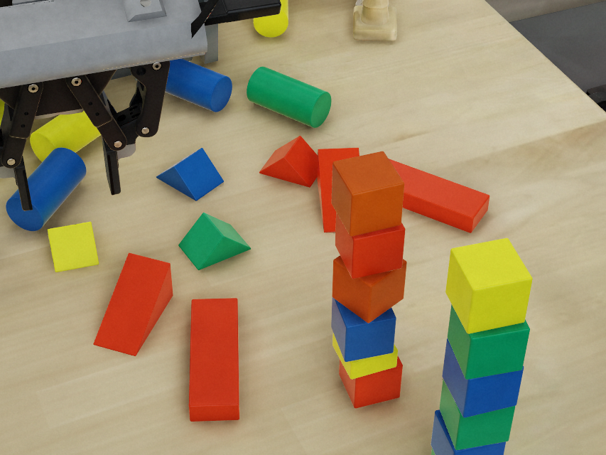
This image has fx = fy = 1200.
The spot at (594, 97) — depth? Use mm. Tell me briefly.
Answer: It's about 1055 mm away.
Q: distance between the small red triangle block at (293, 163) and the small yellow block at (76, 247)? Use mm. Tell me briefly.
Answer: It's about 168 mm.
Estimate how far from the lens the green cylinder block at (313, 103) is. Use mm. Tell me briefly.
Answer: Depth: 903 mm.
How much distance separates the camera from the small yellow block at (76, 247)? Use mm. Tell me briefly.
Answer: Roughly 804 mm from the viewpoint.
